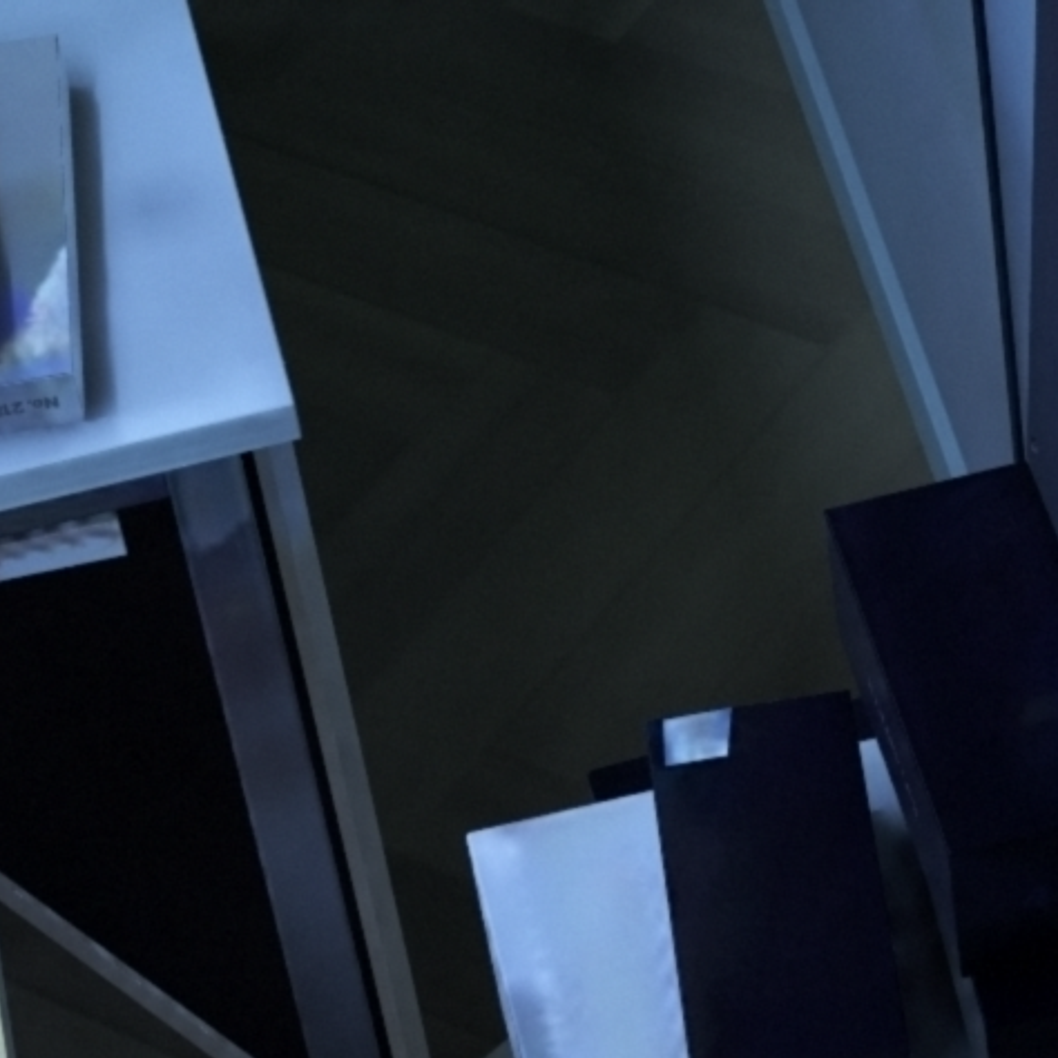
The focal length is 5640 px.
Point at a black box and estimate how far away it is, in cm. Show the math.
Position in the image: (822, 1047)
Opposite edges: (676, 960), (890, 929)
Span in the image = √((890 - 676)² + (960 - 929)²) = 216 px
Physical span ≈ 8.7 cm
Depth = focal length · physical span / span in the image = 5640 · 8.7 / 216 = 227.2 cm
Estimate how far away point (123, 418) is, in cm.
239.7
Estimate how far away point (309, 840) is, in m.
2.622
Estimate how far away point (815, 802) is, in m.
2.322
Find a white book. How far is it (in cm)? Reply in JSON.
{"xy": [14, 132], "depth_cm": 248.7}
